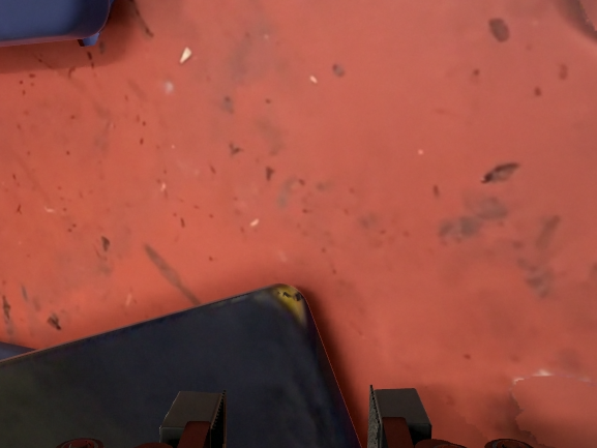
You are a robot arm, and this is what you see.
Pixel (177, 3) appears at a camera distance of 173 mm.
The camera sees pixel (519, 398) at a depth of 153 mm.
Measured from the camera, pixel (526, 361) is 152 mm away.
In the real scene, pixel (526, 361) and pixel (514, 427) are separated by 15 mm, point to point.
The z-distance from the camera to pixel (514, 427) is 155 mm.
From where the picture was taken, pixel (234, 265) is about 178 mm away.
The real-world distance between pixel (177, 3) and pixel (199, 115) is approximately 27 mm.
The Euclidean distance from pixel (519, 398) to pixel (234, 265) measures 73 mm.
